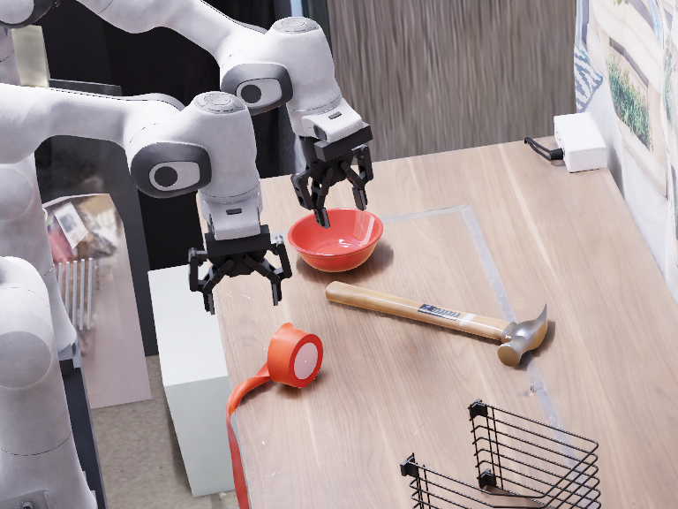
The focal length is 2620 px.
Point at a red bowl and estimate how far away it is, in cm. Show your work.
Position in the image: (357, 244)
Edge pixels: (287, 239), (378, 239)
Size in the image = 378 - 287 = 91 px
True size ≈ 15.7 cm
Depth = focal length · true size / size in the image = 2620 · 15.7 / 91 = 452.0 cm
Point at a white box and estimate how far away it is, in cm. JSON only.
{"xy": [578, 137], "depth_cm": 468.3}
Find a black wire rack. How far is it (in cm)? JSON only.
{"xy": [412, 471], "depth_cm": 367.6}
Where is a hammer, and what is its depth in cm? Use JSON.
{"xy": [519, 332], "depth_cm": 416.0}
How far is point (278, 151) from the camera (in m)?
6.039
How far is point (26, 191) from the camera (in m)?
4.055
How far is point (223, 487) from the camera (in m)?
5.440
